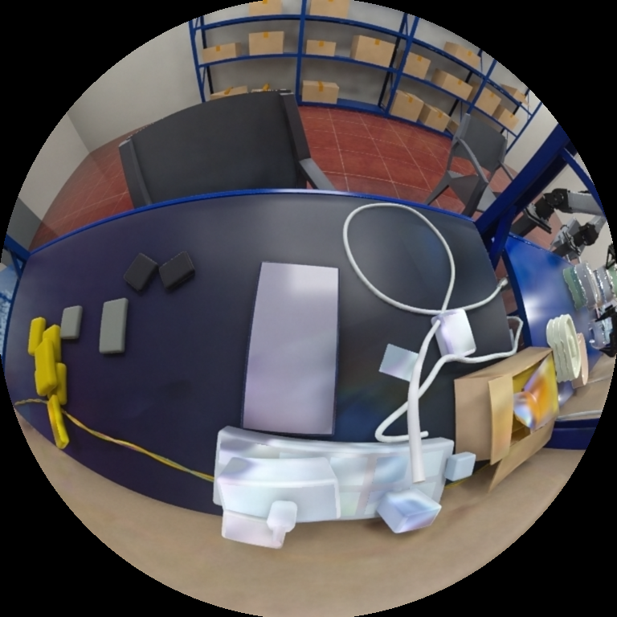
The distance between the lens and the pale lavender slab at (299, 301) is 8.0 inches.
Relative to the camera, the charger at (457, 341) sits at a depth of 7.6 inches.
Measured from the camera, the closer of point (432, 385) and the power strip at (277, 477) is the power strip at (277, 477).
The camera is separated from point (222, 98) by 12.3 inches.
